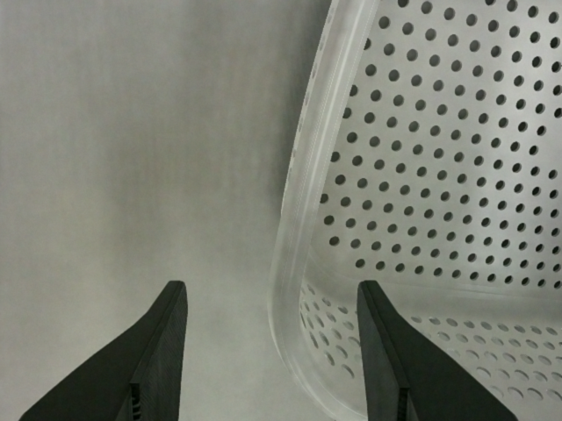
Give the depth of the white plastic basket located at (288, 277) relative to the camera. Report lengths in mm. Approx. 207 mm.
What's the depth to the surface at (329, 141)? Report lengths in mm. Approx. 192 mm.
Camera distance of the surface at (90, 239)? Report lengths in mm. Approx. 278 mm.
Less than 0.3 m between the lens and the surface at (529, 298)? No.
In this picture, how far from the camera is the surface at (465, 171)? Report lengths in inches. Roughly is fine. Approx. 12 in.
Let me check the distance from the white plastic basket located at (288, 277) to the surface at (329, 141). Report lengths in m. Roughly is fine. Approx. 0.05 m.
